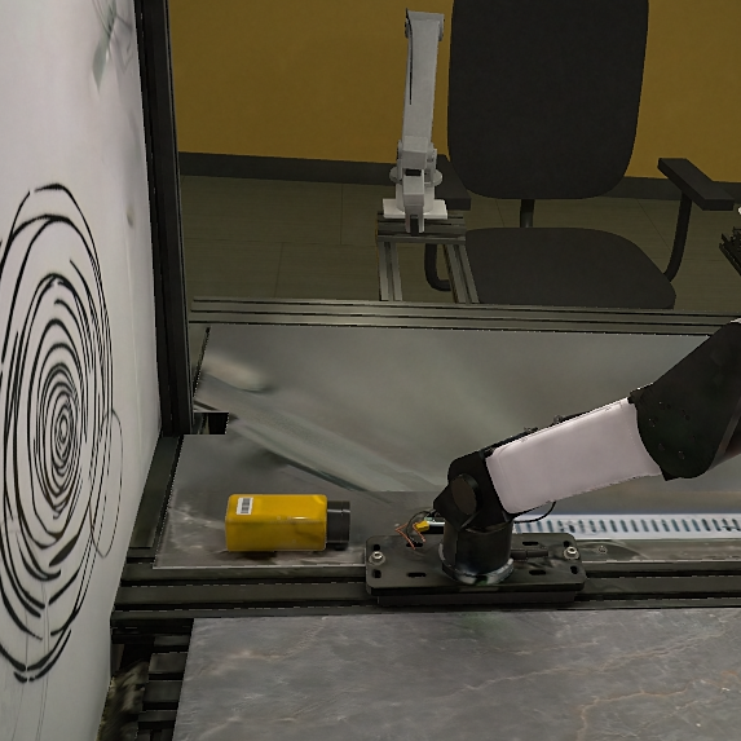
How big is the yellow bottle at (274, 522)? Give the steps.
Physical size ≈ 9.0 cm
Edges: (225, 522), (325, 522)
Size in pixels = 325 - 225 = 100 px
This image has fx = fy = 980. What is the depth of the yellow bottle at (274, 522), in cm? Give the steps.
Distance = focal length · physical size / size in pixels = 980 · 9.0 / 100 = 88.2 cm
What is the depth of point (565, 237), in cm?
237.8
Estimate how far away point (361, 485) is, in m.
1.016
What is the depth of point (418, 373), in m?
1.219
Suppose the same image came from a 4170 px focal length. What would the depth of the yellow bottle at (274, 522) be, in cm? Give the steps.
Distance = focal length · physical size / size in pixels = 4170 · 9.0 / 100 = 375.3 cm
